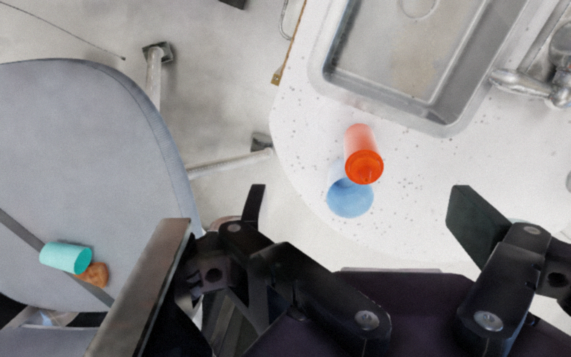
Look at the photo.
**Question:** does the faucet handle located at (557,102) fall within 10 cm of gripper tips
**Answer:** No.

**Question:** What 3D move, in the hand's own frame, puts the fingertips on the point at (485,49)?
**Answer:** 16.8 cm to the right / 5.1 cm up / 23.2 cm forward.

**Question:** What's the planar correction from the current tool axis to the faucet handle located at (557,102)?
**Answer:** 20.6 cm to the right / 1.1 cm up.

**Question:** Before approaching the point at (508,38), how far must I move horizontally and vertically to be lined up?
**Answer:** 17.7 cm to the right / 6.3 cm up.

